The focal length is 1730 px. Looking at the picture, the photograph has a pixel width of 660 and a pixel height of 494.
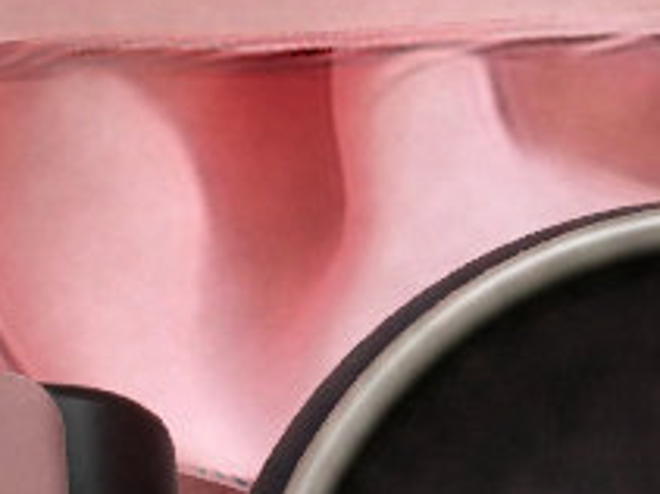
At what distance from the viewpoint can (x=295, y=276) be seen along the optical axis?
0.723 feet

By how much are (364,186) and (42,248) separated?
4.1 centimetres

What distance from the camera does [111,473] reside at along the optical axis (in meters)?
0.083

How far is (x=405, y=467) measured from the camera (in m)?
0.066

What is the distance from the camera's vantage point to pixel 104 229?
21.9cm

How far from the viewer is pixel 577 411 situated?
0.081 meters

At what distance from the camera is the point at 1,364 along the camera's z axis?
0.219 meters

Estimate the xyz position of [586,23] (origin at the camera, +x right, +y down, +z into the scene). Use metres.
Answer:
(0.032, -0.028, 0.217)

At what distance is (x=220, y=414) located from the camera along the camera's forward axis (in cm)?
21.4

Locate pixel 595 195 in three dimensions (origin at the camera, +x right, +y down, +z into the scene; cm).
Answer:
(3.4, -0.7, 21.6)

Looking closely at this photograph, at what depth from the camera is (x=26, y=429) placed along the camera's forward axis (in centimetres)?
7.9

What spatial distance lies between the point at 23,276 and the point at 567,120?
0.232ft

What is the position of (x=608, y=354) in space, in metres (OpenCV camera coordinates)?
(0.012, 0.005, 0.071)

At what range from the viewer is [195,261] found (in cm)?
22.0
